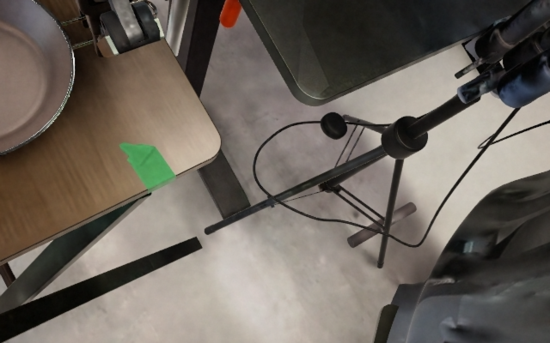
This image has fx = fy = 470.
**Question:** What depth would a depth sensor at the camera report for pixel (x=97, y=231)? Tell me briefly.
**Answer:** 17.1 in from the camera.

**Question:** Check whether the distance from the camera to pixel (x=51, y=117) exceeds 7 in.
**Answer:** Yes.

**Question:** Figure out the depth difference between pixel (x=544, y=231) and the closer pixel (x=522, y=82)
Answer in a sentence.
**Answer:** It's 5.6 in deeper.

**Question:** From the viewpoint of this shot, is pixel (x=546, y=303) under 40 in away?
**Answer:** Yes.

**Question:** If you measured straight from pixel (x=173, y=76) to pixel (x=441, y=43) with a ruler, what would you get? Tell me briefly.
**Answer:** Estimated: 9.7 in.

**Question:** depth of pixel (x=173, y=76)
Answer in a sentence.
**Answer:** That's 15.3 in.

